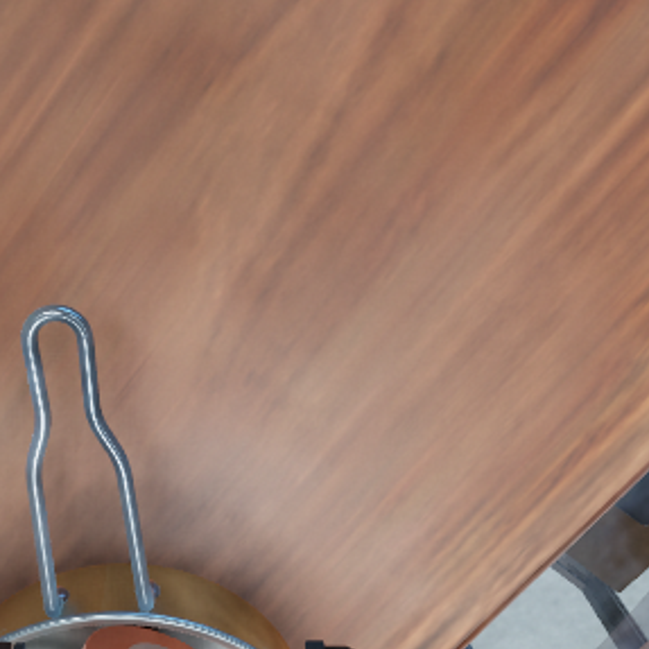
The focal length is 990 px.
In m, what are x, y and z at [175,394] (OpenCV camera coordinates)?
(-0.033, 0.015, 0.213)

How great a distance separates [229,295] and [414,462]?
0.058 metres

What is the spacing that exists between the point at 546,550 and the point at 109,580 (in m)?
0.102

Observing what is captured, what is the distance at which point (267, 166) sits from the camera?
0.199m

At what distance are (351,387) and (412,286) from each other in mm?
26

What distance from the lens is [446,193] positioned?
0.206 metres

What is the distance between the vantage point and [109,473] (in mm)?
218

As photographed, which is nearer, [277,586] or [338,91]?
[338,91]

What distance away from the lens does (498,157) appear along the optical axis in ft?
0.673

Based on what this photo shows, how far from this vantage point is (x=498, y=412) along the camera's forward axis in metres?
0.225

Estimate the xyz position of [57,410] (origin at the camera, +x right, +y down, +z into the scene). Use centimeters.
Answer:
(-5.8, 1.9, 21.1)

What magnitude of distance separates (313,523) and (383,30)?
108 mm

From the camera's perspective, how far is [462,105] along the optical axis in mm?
201

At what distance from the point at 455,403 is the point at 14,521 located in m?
0.103

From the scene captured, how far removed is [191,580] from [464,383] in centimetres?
7.5

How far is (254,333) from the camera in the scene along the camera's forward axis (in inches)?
8.31

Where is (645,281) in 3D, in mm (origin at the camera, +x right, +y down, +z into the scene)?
(66, -8, 219)

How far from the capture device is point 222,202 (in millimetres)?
201

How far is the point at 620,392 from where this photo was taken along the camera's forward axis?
0.745ft
